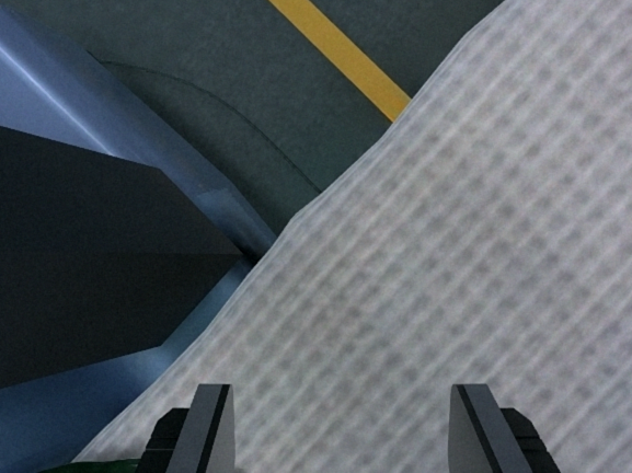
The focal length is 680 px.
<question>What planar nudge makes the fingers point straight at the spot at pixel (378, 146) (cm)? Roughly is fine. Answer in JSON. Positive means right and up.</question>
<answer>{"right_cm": 2, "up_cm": 4}</answer>
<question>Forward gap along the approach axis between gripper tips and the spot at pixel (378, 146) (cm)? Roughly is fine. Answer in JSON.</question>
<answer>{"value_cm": 15}</answer>
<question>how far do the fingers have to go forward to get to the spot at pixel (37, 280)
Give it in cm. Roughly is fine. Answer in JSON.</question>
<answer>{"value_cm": 28}</answer>
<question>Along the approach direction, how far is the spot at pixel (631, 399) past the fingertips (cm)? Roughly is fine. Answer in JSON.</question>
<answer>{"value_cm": 9}</answer>
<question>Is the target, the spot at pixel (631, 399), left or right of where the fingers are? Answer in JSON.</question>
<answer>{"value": "right"}</answer>
